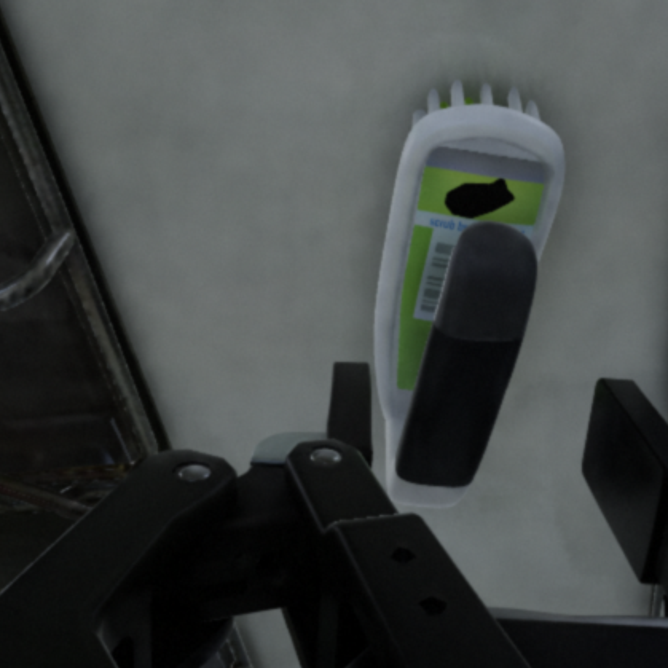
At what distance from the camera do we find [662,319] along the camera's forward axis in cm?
25.6

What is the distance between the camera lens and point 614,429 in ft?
0.51

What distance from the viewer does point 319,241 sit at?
9.61 inches

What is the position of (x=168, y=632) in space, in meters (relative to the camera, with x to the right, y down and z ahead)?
(-0.023, 0.042, 0.120)

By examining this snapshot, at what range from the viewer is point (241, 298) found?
10.17 inches

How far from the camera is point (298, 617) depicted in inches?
4.89

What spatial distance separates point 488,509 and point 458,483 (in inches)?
4.44

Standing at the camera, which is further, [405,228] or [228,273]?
[228,273]

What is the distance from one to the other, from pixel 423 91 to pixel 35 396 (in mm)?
185

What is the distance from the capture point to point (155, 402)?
11.29 inches

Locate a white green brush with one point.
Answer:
(485, 244)

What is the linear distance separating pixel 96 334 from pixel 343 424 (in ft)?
0.46

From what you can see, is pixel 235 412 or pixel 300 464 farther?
pixel 235 412

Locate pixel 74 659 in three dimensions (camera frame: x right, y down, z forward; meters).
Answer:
(-0.025, 0.032, 0.083)

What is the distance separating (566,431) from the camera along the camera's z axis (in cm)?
28.7

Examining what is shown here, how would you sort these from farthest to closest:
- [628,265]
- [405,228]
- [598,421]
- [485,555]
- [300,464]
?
1. [485,555]
2. [628,265]
3. [405,228]
4. [598,421]
5. [300,464]

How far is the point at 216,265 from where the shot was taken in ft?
0.82

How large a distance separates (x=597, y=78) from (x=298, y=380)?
130 millimetres
